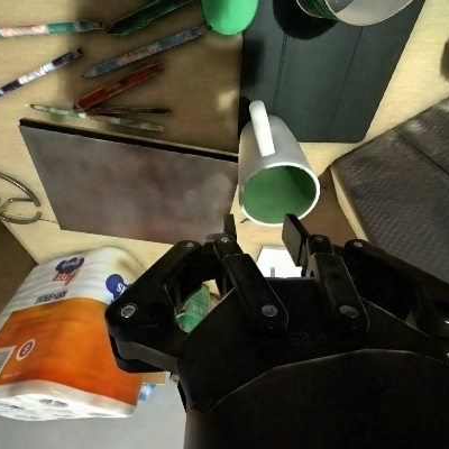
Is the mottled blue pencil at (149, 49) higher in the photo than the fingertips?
yes
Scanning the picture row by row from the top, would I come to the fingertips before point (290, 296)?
yes
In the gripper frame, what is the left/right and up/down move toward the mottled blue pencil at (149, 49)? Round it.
0.11 meters left and 0.15 meters up
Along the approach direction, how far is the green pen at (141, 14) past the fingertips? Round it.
0.19 meters
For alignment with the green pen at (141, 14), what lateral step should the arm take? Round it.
0.12 meters left
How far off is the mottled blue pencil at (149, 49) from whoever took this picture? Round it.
0.29 meters
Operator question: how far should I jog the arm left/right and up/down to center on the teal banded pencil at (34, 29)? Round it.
0.25 meters left and 0.17 meters up
